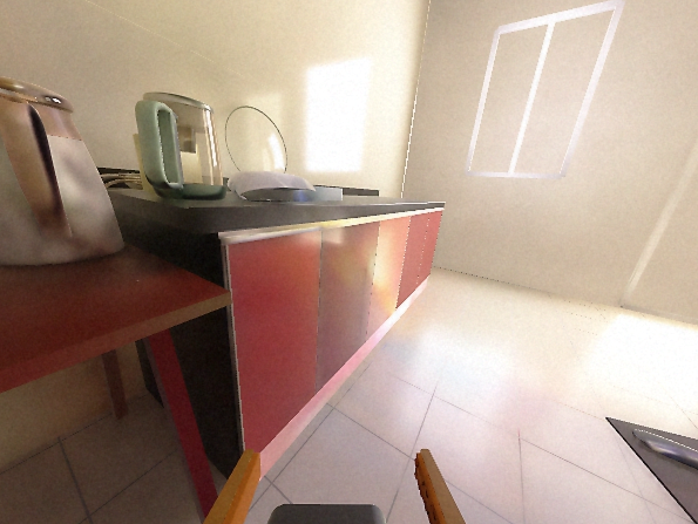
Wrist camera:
Are the camera and the white sheet @ (275, 178) less than 60 inches apart?
Answer: Yes
Which is at less depth: the white kettle @ (41, 158) or the red cabinet door @ (275, 279)?
Answer: white kettle
Which one is less deep in the scene, point (120, 97) or point (282, 81)?
Answer: point (120, 97)
Estimate the distance between the camera and point (302, 260). I need it in inches.
Answer: 23.3
What's the depth to point (93, 446) (inches)?
Answer: 27.3
What's the 3D distance the white sheet @ (275, 178) to the red cabinet door @ (275, 279) (inches)?
Answer: 10.4
